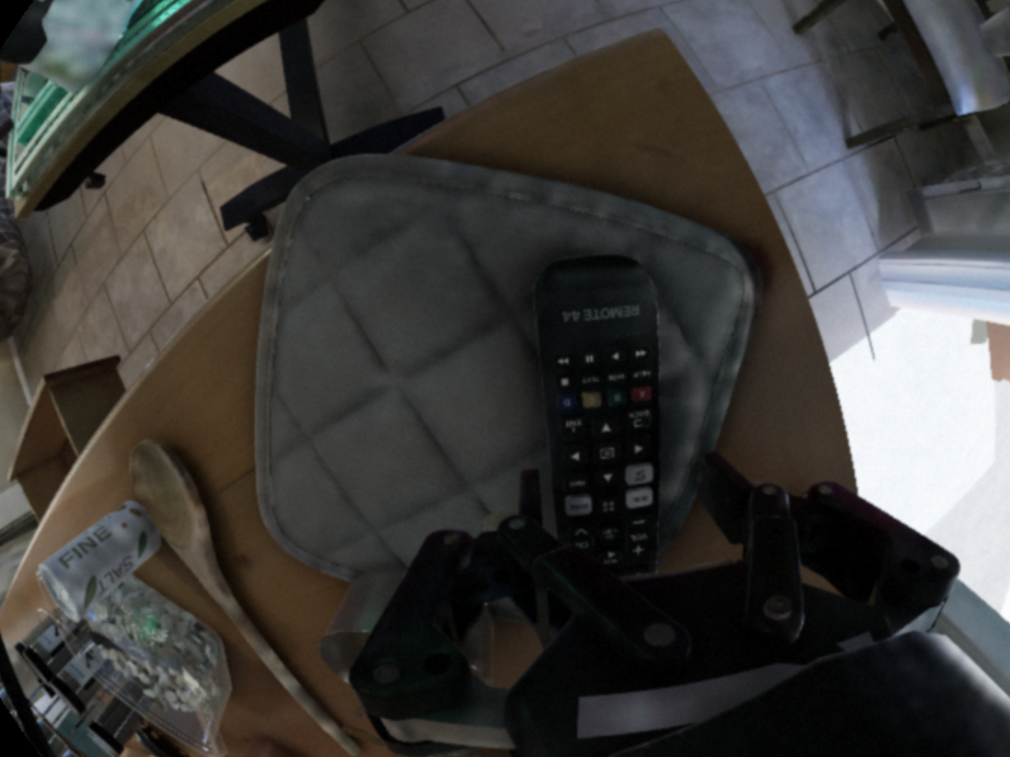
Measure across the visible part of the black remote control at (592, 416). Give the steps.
Actual span ≈ 4.1 cm
Edge pixels: (545, 421), (660, 410)
Apparent span = √((660 − 545)² + (421 − 410)²) = 116 px
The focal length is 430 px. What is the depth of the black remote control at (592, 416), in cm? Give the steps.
Depth = focal length × actual span / apparent span = 430 × 4.1 / 116 = 15.2 cm
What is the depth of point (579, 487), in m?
0.153
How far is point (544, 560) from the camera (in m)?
0.090
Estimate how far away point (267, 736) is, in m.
0.256
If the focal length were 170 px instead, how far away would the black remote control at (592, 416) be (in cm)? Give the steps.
Depth = focal length × actual span / apparent span = 170 × 4.1 / 116 = 6.0 cm
